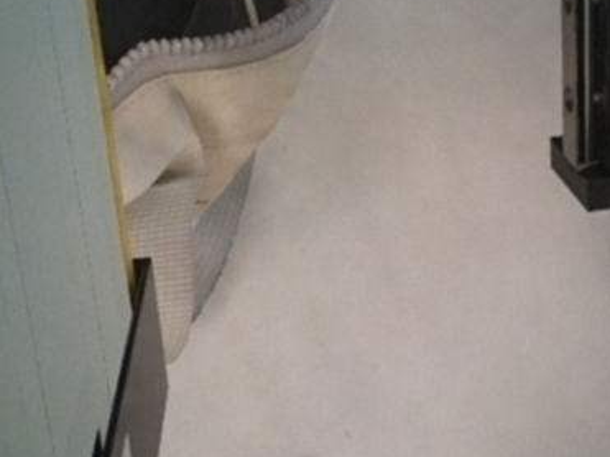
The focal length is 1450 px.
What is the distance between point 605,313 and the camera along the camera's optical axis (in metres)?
0.665

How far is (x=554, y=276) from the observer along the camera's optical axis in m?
0.643

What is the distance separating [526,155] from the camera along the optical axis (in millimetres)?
647

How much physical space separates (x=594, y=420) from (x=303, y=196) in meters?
0.191

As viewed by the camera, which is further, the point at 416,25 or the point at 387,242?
the point at 416,25

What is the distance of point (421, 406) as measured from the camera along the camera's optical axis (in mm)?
562

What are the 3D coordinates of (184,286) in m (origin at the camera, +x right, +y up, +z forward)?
(-0.029, -0.014, 0.354)

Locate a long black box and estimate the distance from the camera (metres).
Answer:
[142,392], 0.252 metres

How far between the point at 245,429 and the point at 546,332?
0.608 feet

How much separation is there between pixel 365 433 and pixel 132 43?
0.167 metres

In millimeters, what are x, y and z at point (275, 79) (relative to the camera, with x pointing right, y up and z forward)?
(-7, 38, 369)

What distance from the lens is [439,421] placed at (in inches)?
22.35

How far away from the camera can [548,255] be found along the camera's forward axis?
64.3cm

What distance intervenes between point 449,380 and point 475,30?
161 mm

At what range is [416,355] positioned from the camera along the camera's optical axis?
566 millimetres

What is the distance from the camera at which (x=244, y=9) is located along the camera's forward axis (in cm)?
45.6

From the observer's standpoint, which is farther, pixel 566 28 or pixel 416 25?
pixel 416 25

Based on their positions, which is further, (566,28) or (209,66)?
(209,66)
